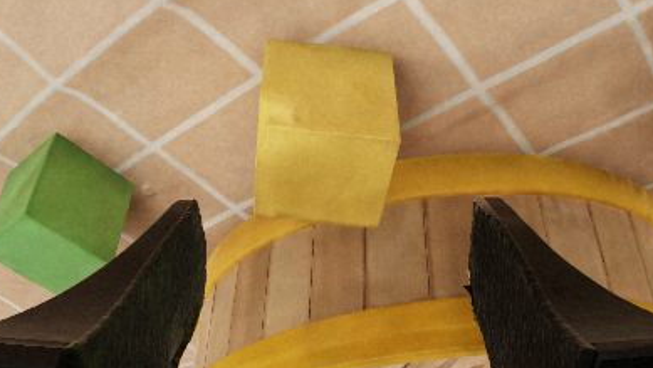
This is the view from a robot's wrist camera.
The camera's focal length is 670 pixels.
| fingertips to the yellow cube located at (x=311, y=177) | 0.9 in. |
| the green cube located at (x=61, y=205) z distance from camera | 7.5 in. |
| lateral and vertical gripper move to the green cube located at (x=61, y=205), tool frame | 3.4 in left; 0.6 in down. |
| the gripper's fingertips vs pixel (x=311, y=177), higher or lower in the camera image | Lower. |
